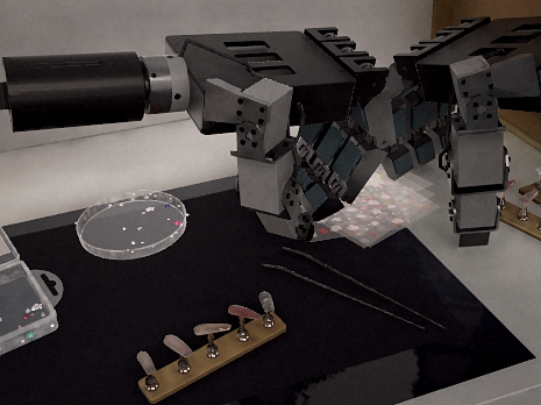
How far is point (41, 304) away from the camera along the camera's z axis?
1.640 feet

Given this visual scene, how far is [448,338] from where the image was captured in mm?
458

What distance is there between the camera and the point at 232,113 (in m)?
0.416

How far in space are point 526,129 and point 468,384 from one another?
38.5cm

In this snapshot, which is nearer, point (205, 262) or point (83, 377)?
point (83, 377)

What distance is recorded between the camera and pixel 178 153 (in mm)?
721

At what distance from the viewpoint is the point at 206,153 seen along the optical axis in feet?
2.355

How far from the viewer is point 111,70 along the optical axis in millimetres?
427

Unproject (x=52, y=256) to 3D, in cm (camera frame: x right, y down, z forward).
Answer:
(-19.4, 4.8, 56.1)

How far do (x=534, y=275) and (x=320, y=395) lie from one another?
217 mm

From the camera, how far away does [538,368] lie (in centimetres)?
43.1

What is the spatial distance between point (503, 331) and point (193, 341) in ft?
0.748

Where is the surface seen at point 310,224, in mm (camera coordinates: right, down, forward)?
(31, 17, 497)

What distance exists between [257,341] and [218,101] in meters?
0.174

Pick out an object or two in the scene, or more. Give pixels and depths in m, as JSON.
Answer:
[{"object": "clear round dish", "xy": [97, 241], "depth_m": 0.575}, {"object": "colorful sticker sheet", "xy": [417, 203], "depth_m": 0.607}, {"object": "wooden strip", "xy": [212, 357], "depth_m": 0.444}]

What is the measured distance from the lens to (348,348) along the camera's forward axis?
0.453 metres

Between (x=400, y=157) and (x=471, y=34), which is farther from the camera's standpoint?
(x=400, y=157)

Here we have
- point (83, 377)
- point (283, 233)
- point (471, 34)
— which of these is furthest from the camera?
point (471, 34)
